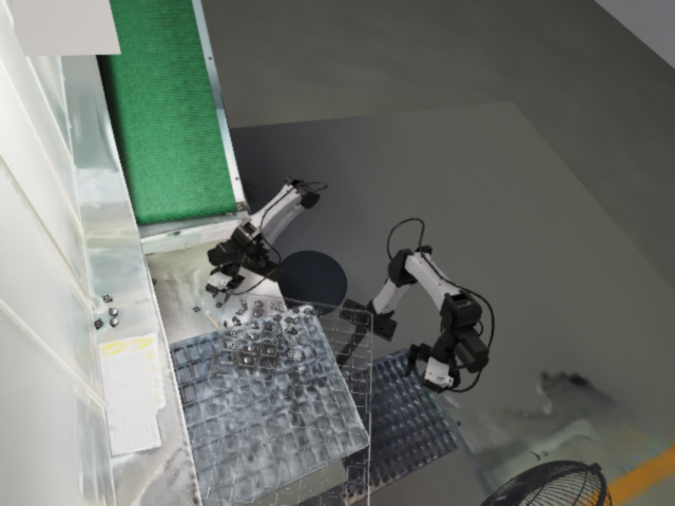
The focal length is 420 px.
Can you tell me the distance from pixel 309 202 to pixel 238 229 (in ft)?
0.833

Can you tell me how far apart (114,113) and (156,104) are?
5.54 inches

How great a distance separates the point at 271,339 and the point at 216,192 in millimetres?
608

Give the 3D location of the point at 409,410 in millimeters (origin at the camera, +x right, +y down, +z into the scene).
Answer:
(289, 630, 1664)

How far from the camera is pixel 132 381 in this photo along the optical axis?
892 mm

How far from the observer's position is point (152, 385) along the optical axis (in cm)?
89.6

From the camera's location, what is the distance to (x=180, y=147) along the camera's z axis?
4.792 ft

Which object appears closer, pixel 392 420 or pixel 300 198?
pixel 300 198

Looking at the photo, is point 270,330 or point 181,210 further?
point 181,210

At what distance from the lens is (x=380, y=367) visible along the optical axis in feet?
5.696

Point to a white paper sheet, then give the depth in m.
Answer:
(138, 392), 0.882 m

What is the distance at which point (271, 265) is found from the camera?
1.550 metres

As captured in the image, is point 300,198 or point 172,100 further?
point 172,100

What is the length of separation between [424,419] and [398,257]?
85.3 centimetres

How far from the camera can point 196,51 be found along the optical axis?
1.584 metres

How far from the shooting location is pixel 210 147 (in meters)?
1.495

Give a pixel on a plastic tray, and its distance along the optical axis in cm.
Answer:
[237,472], 93.2 cm

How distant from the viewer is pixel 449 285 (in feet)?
3.380

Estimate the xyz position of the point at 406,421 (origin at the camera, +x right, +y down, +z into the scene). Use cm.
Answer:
(27.2, 66.2, 163.8)
